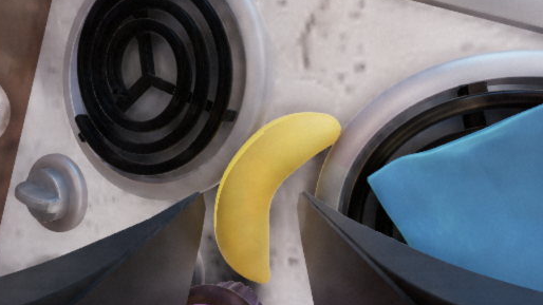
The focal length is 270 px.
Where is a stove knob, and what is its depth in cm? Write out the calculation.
Position in the image: (45, 183)
Opposite edges: (28, 175), (64, 214)
Span in pixels = √((64 − 28)² + (214 − 175)²) = 53 px
Actual span ≈ 3.6 cm
Depth = focal length × actual span ÷ span in pixels = 270 × 3.6 ÷ 53 = 18.3 cm
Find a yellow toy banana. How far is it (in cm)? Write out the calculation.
Position in the image: (243, 255)
Opposite edges: (228, 264), (301, 112)
Span in pixels = √((301 − 228)² + (264 − 112)²) = 169 px
Actual span ≈ 7.4 cm
Depth = focal length × actual span ÷ span in pixels = 270 × 7.4 ÷ 169 = 11.8 cm
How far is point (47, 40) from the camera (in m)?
0.181
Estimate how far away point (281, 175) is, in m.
0.111
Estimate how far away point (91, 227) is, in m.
0.177
